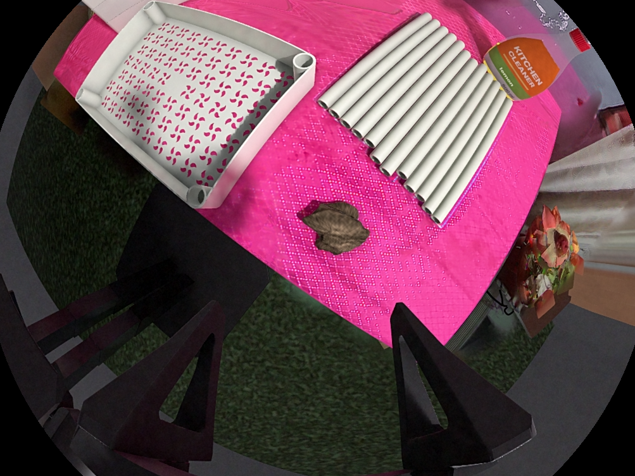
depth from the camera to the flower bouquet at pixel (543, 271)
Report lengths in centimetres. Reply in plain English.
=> The distance from the camera to the flower bouquet at pixel (543, 271) is 44.0cm.
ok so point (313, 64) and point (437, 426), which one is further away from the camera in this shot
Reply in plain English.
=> Looking at point (313, 64) and point (437, 426), the one further back is point (313, 64).
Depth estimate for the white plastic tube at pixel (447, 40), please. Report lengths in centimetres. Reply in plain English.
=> The camera sees the white plastic tube at pixel (447, 40) at a depth of 23.0cm.
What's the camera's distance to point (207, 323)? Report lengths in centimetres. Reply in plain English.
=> The camera sees point (207, 323) at a depth of 8.4cm.
